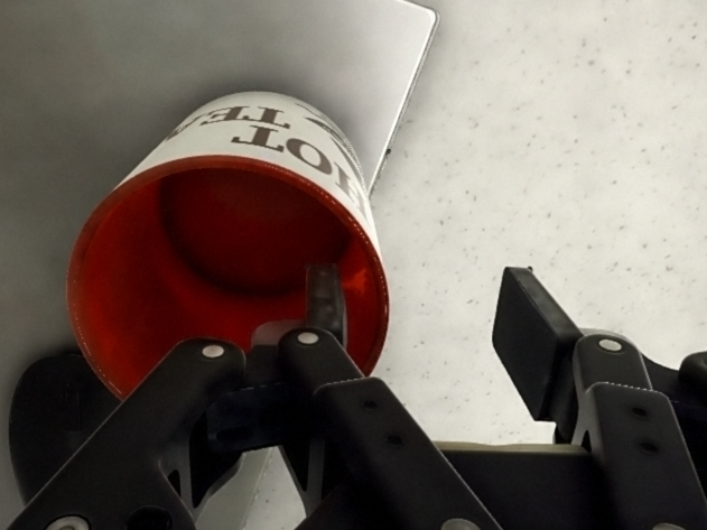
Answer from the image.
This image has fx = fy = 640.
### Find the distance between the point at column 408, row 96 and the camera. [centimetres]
That's 24.0 centimetres.

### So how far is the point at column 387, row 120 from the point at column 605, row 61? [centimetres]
approx 8.8 centimetres

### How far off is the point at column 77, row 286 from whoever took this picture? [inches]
Somewhere near 6.1 inches.

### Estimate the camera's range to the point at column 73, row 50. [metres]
About 0.222 metres from the camera.

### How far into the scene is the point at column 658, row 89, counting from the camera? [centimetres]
That's 26.2 centimetres.

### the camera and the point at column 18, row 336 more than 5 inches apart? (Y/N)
Y

